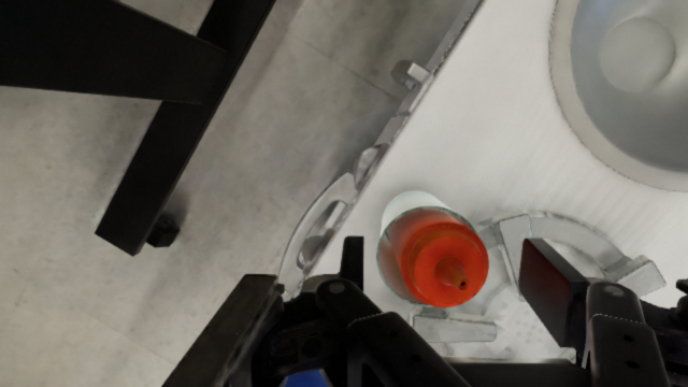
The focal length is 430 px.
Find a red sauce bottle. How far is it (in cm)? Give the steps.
Position in the image: (425, 256)
Opposite edges: (401, 270), (482, 242)
Apparent span = sqrt((482 - 401)^2 + (270 - 242)^2) = 86 px
Actual span ≈ 3.4 cm
Depth = focal length * actual span / apparent span = 430 * 3.4 / 86 = 17.0 cm
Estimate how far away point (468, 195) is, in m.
0.255
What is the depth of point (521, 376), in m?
0.089
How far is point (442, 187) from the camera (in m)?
0.255
